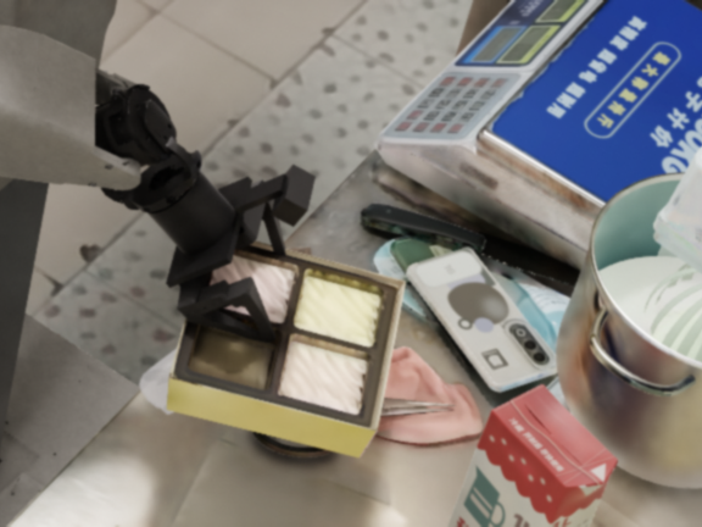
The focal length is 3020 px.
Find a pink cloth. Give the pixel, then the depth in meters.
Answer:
(413,381), 2.720 meters

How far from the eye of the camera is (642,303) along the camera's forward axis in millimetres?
2655

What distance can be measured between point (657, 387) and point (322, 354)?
0.971 feet

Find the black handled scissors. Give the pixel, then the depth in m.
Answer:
(391,409), 2.700 m

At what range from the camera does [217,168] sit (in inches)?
158.19

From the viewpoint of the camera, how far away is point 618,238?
2.658 metres

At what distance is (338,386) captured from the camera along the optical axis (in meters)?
2.553

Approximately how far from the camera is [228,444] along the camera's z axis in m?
2.649

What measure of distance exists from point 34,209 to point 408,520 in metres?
0.565

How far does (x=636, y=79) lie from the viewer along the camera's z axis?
291.7 centimetres

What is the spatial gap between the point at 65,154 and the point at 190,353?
0.694 ft

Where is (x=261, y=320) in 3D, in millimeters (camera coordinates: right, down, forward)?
(-76, 48, 2552)

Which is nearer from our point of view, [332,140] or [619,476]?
[619,476]

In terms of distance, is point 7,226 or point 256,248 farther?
point 7,226

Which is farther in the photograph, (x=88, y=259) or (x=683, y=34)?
(x=88, y=259)

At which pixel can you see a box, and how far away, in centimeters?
[356, 340], 259.1 centimeters

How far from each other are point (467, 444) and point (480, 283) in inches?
7.15

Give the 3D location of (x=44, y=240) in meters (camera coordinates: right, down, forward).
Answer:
(-0.392, -0.029, 3.865)

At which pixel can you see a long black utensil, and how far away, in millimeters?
[500,254], 2858 millimeters

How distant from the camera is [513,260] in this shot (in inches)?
112.38

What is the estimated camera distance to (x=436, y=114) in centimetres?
289.7

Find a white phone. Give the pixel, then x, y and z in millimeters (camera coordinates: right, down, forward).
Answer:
(496,325), at (134, 57, 2784)
